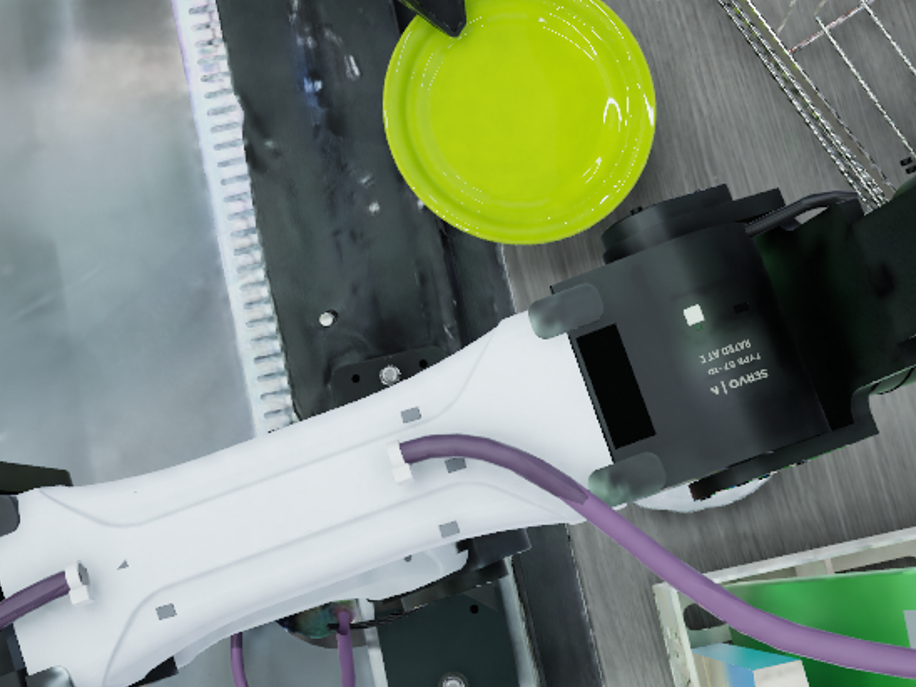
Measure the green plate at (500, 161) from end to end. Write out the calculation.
Actual size ≈ 15.1 cm
Endpoints: (411, 188), (629, 30)
Size in pixels = √((629 - 411)² + (188 - 30)²) = 269 px
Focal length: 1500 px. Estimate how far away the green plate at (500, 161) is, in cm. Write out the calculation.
Depth = focal length · actual size / size in pixels = 1500 · 15.1 / 269 = 84.2 cm
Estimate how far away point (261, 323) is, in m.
0.891
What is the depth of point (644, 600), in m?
0.854
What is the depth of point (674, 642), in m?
0.804
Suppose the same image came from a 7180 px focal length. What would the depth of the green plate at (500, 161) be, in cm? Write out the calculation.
Depth = focal length · actual size / size in pixels = 7180 · 15.1 / 269 = 403.0 cm
